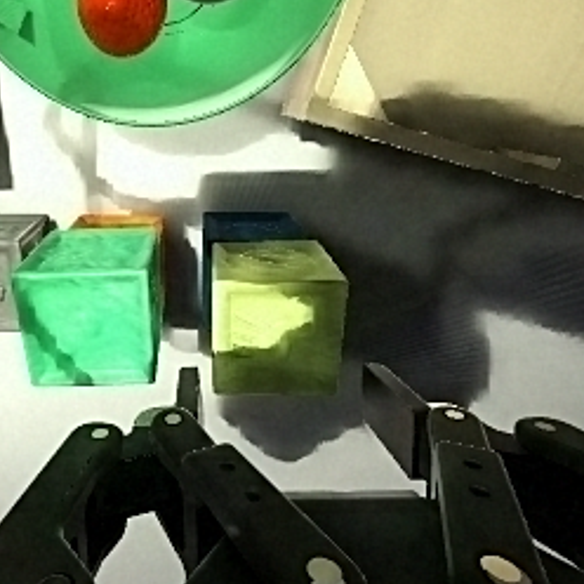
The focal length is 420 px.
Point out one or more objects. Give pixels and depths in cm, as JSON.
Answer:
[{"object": "yellow-green block", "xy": [290, 297], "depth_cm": 17.7}, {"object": "green block", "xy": [107, 326], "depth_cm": 16.1}, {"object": "small red fruit", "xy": [137, 12], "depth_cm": 16.2}]

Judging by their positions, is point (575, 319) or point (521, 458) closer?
point (521, 458)

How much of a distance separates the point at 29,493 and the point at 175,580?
39.5cm

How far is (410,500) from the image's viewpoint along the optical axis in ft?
0.32

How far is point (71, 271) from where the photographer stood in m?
0.14

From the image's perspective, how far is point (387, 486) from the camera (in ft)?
1.30

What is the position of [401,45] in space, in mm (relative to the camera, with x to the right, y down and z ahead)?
(53, -135, 237)

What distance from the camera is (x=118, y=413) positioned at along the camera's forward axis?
1.007 ft

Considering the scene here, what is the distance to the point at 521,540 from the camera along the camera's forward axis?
0.269ft

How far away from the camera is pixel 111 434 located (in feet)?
0.34

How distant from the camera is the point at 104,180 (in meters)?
0.23

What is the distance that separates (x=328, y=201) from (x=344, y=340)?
0.10m

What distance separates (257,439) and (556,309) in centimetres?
22.7

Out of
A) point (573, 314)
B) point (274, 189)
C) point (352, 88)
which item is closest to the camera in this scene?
point (352, 88)

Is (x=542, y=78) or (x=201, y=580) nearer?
(x=201, y=580)

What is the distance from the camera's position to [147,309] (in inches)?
6.24

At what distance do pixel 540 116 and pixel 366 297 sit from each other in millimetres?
142

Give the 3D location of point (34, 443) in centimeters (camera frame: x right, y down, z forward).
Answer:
(-20.4, 11.7, 30.2)
